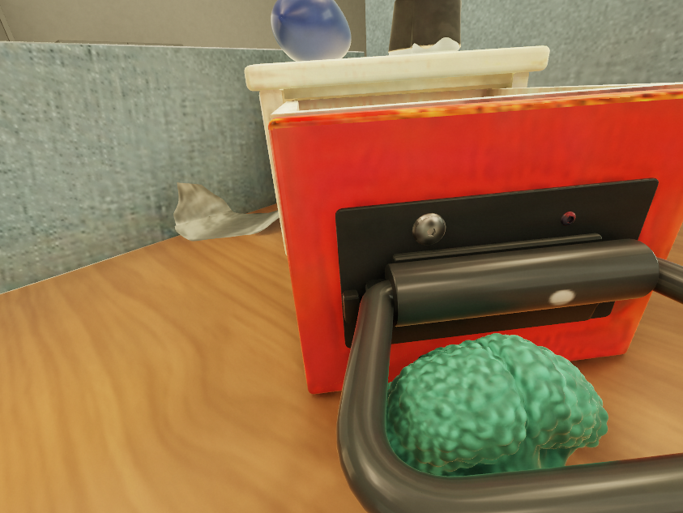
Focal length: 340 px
How much distance separates the camera from the spot at pixel x=116, y=396? Use cm. Number only. -> 12.0
Please report the distance between the lens and the purple blue egg at x=313, y=23. Use cm. Number only. -> 19.8
Depth comparison between the spot at pixel x=147, y=391 and the red-fronted drawer at x=598, y=194: which is farther? -> spot at pixel x=147, y=391
What's the depth to the spot at pixel x=608, y=177? Use cm. Number only. -> 9.0
How far would I have to move to get from the purple blue egg at x=313, y=23 to the red-fronted drawer at x=598, y=194 in a straight line? Use cm. Number only. -> 18.1
